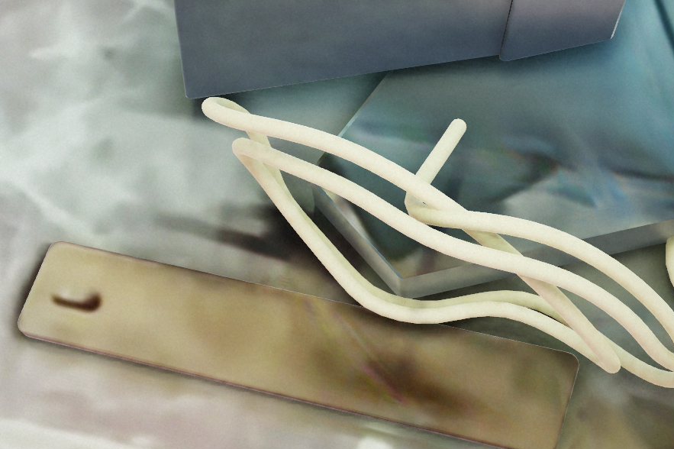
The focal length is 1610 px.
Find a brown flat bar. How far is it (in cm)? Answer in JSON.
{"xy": [166, 324], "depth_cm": 36.7}
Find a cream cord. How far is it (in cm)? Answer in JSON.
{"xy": [498, 304], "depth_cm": 36.1}
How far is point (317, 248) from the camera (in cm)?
36.0
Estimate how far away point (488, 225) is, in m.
0.294
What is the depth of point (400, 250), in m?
0.354
